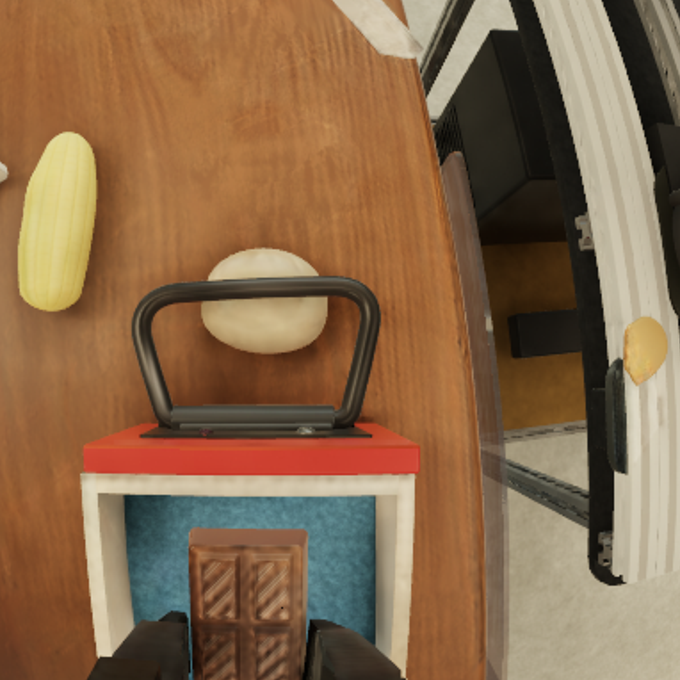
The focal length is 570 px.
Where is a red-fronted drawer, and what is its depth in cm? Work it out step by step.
Pixel: (129, 465)
Edge pixels: (83, 457), (414, 479)
Apparent span = √((414 − 83)² + (479 − 457)²) = 332 px
True span ≈ 11.0 cm
Depth = focal length × true span / apparent span = 570 × 11.0 / 332 = 18.9 cm
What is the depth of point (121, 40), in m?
0.263
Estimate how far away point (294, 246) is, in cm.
26.4
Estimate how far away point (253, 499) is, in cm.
22.5
